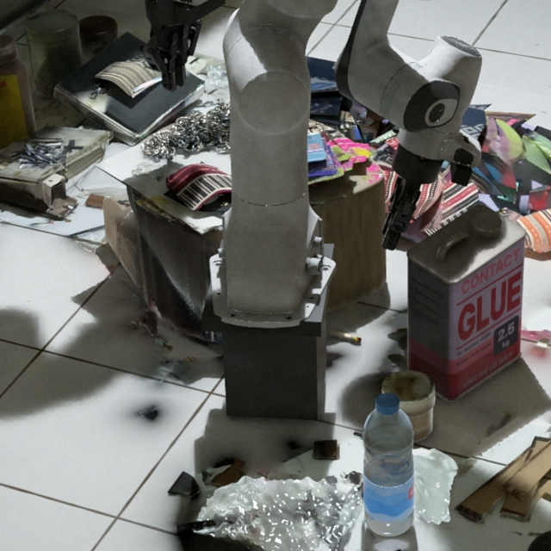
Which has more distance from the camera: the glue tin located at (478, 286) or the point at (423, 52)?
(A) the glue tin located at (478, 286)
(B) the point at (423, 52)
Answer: B
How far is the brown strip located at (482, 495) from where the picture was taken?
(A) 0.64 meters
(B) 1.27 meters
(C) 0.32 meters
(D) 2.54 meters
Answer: D
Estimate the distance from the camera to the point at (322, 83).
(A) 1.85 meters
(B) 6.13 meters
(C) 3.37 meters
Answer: C
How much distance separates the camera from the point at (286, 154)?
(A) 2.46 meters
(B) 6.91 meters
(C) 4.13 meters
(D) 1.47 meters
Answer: A
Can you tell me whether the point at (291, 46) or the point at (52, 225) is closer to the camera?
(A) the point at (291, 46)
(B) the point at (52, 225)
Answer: A
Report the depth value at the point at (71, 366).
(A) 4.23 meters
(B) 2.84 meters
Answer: B
